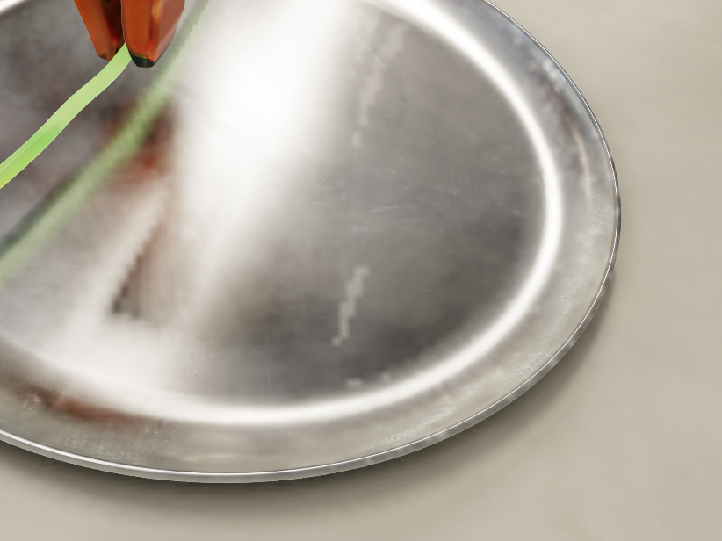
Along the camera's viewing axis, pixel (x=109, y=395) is 0.167 meters out.
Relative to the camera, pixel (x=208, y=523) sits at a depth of 0.156 meters.
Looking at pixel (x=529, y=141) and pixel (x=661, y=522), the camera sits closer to pixel (x=661, y=522).
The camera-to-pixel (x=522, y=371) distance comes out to 0.184 meters.
